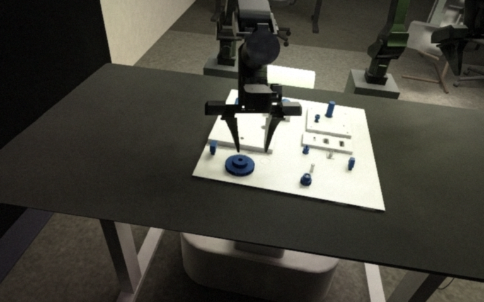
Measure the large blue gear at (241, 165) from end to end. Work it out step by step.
Real size ≈ 6.1 cm
Endpoints: (225, 165), (254, 165)
Size in the image = 254 - 225 = 29 px
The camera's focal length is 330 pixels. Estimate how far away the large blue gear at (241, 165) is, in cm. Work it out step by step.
Distance from the camera = focal length × real size / size in the image = 330 × 6.1 / 29 = 69.4 cm
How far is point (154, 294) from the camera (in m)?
1.347
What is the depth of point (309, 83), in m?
1.146
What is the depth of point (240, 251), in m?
1.196
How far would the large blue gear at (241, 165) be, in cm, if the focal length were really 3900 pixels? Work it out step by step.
Distance from the camera = focal length × real size / size in the image = 3900 × 6.1 / 29 = 820.3 cm
